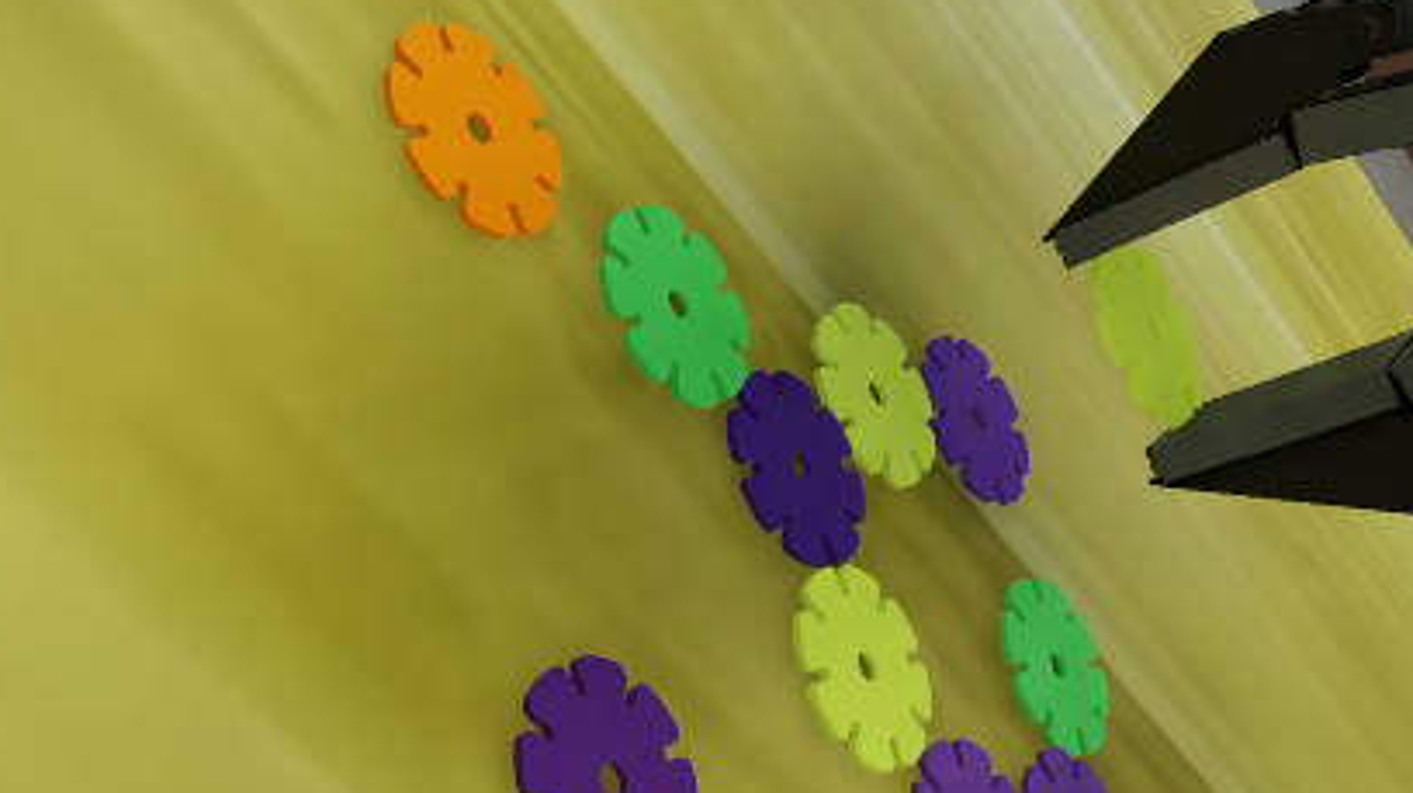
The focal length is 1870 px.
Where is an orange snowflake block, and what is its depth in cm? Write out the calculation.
Position in the image: (458, 74)
Endpoints: (420, 24), (525, 235)
Size in the image = sqrt((525 - 420)**2 + (235 - 24)**2) = 236 px
Actual size ~ 3.2 cm
Distance = focal length * actual size / size in the image = 1870 * 3.2 / 236 = 25.4 cm
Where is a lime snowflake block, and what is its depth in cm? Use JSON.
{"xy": [1158, 382], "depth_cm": 29.6}
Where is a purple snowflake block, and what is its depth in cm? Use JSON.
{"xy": [583, 732], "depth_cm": 23.4}
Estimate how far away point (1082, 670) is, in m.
0.33
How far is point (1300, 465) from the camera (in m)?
0.28
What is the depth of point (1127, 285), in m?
0.30
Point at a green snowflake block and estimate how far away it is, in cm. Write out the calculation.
Position in the image: (635, 244)
Endpoints: (630, 211), (717, 401)
Size in the image = sqrt((717 - 630)**2 + (401 - 211)**2) = 209 px
Actual size ~ 3.1 cm
Distance = focal length * actual size / size in the image = 1870 * 3.1 / 209 = 27.7 cm
